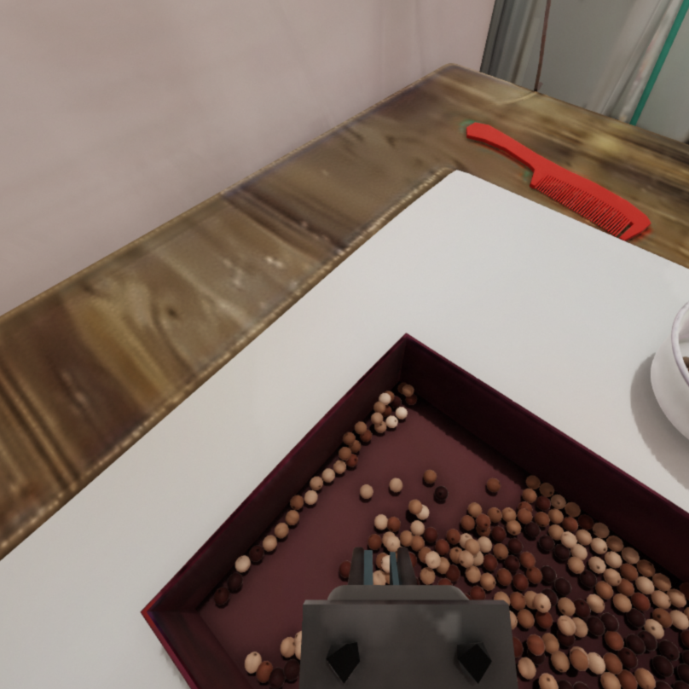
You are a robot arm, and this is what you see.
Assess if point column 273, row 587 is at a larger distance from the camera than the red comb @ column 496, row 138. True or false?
false
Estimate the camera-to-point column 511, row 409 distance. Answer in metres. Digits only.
0.194
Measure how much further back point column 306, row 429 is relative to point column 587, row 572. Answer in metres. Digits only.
0.061
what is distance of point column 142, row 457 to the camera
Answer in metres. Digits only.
0.244
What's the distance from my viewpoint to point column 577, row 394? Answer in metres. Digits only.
0.248
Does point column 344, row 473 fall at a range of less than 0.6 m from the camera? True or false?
true
